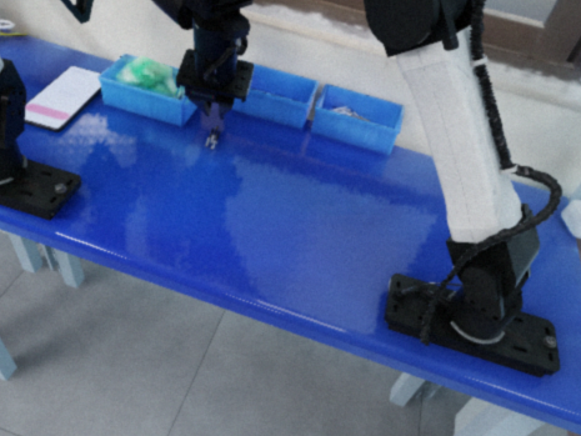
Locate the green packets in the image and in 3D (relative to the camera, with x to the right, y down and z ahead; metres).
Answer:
(160, 78), at (-0.209, -0.224, 0.761)

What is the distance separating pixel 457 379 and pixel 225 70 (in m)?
0.482

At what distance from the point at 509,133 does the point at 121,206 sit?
0.624 metres

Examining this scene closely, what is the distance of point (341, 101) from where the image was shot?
839 mm

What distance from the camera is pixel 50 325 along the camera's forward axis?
130.9 cm

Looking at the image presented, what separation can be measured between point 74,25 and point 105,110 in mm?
243

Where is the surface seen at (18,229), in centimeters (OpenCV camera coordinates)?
(-34.8, 1.4, 60.7)

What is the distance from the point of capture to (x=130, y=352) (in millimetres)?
1293

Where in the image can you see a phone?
(61, 108)

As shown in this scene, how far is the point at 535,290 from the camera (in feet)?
2.129

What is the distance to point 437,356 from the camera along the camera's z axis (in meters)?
0.559

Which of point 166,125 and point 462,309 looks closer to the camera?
point 462,309

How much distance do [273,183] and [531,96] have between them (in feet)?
1.394

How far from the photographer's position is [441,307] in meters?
0.575

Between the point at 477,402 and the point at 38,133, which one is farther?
the point at 477,402

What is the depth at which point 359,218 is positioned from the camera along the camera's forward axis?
0.691 m

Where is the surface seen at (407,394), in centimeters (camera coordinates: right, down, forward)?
(30.2, 45.4, 125.7)

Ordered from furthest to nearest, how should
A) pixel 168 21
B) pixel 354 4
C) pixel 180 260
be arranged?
1. pixel 168 21
2. pixel 354 4
3. pixel 180 260

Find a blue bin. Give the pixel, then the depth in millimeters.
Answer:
(380, 133), 773 millimeters

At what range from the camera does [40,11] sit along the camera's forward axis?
2.896ft
